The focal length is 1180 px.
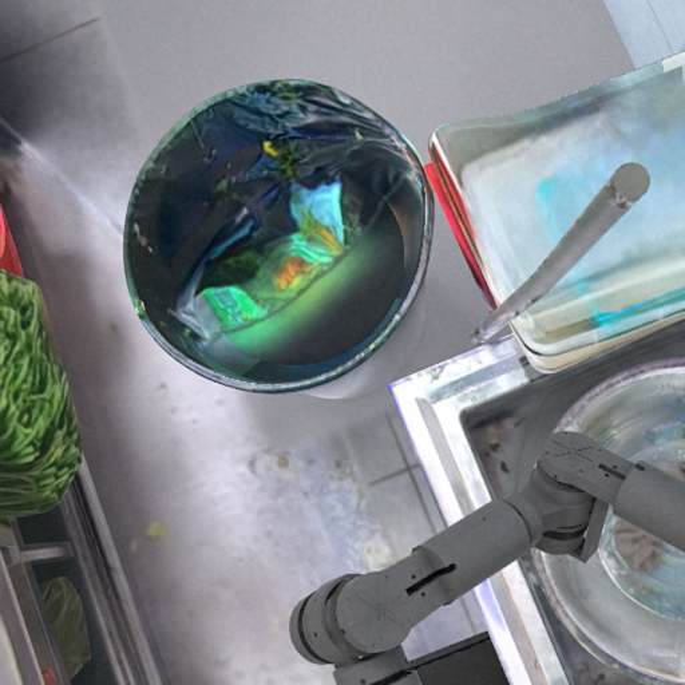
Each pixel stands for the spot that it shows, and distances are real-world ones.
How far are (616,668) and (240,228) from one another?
91.7 centimetres

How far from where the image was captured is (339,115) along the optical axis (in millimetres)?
1814

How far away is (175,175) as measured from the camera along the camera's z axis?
1.867 meters

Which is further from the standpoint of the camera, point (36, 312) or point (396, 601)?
point (36, 312)

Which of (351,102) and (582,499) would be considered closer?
(582,499)

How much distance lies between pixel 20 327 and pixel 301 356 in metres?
0.483

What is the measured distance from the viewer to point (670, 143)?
150.0cm

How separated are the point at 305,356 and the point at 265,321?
9.2cm

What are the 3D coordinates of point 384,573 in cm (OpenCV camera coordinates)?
(4.6, 25.2, 128.9)

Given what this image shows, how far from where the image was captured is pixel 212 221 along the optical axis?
1952mm

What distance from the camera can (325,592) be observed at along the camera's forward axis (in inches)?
51.45

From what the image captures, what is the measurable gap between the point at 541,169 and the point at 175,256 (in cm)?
66.4

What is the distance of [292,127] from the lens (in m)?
1.873

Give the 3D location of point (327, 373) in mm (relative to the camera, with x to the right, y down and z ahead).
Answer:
(-23, 46, 1736)

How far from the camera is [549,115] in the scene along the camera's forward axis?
1.526m

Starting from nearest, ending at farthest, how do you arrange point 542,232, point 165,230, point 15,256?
point 542,232, point 165,230, point 15,256

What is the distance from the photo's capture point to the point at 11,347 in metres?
1.962
